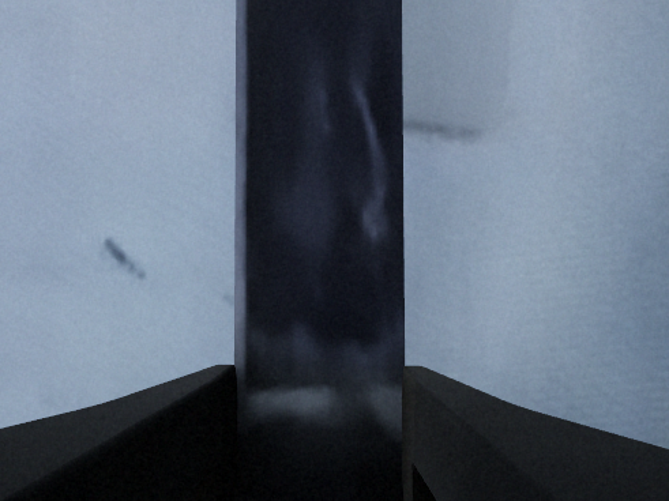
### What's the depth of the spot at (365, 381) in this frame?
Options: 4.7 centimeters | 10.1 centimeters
10.1 centimeters

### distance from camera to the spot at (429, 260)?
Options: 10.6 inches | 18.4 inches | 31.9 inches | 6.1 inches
6.1 inches

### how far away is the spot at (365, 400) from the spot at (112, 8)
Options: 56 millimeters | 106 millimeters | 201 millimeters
106 millimeters

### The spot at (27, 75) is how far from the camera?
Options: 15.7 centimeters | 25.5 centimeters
15.7 centimeters

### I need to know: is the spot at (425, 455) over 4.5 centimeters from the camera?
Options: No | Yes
Yes

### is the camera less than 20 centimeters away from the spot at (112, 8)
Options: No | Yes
Yes

